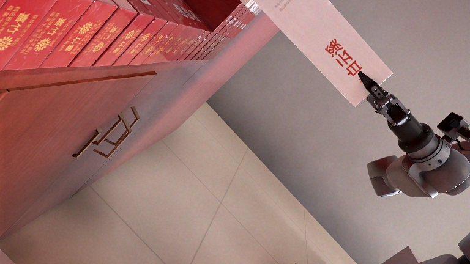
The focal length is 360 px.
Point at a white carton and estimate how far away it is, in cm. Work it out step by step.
Pixel: (300, 22)
Edge pixels: (304, 54), (343, 17)
Size in the image = sqrt((343 - 304)**2 + (54 - 17)**2) = 54 px
Physical size ~ 9.1 cm
Depth = focal length * physical size / size in the image = 360 * 9.1 / 54 = 60.7 cm
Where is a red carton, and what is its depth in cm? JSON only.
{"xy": [63, 11], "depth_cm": 31.2}
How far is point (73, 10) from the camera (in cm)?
32.2
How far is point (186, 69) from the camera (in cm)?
99.8
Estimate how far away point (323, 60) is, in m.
0.656
